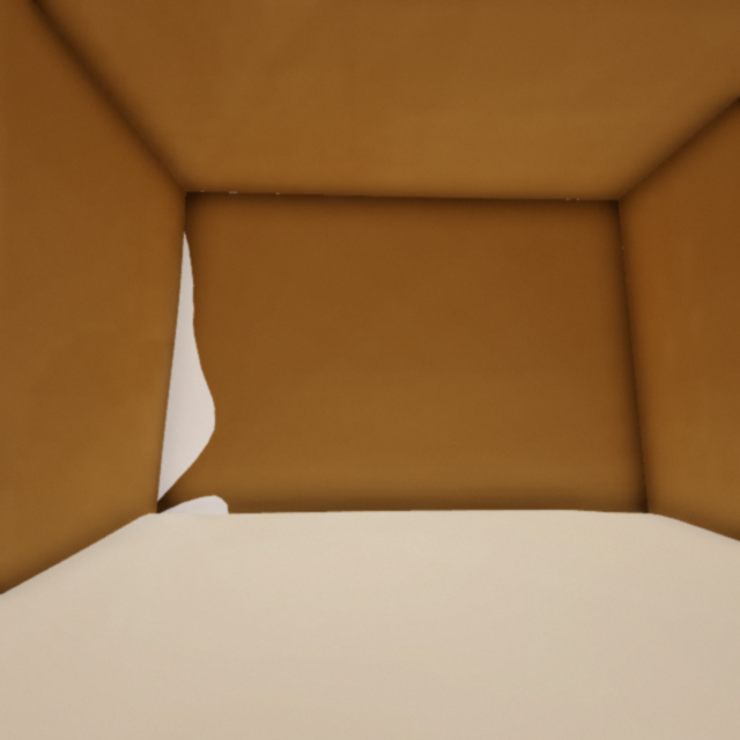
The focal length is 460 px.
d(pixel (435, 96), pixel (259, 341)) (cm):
8.6
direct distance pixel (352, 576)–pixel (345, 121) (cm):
10.8
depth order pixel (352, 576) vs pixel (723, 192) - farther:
pixel (723, 192)
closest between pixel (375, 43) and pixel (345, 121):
pixel (375, 43)
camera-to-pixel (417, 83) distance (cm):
10.6
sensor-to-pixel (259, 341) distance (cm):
15.1
